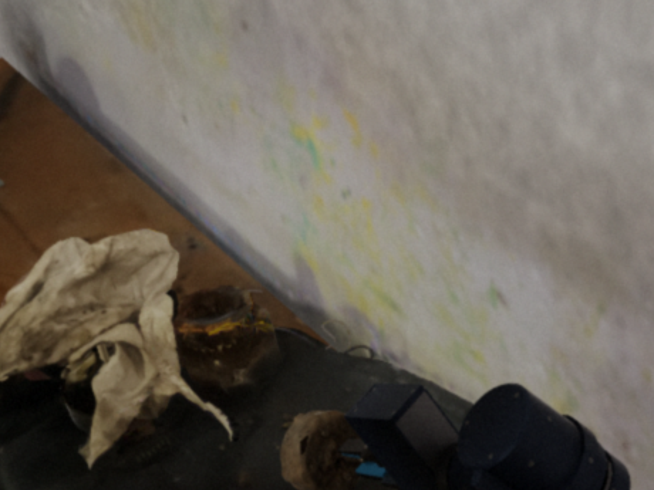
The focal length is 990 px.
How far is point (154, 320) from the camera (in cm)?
112.0
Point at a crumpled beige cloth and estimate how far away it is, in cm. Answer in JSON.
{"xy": [98, 297], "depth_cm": 113.4}
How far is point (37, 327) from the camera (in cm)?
105.6
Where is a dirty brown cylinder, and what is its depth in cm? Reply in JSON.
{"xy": [215, 323], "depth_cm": 109.9}
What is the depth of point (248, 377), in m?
1.10
